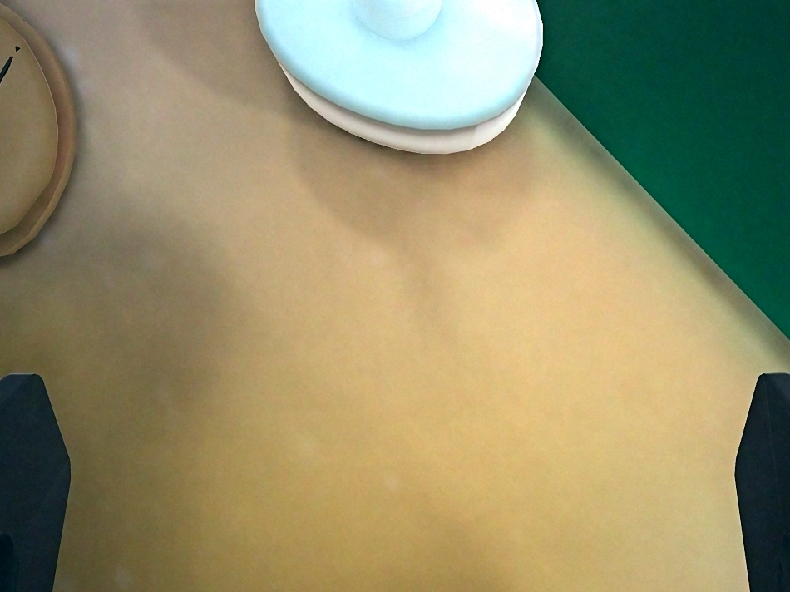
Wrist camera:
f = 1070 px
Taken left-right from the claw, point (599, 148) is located 32mm to the right.
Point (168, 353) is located 96mm from the end effector's fingertips.
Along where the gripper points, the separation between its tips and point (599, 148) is 91mm.
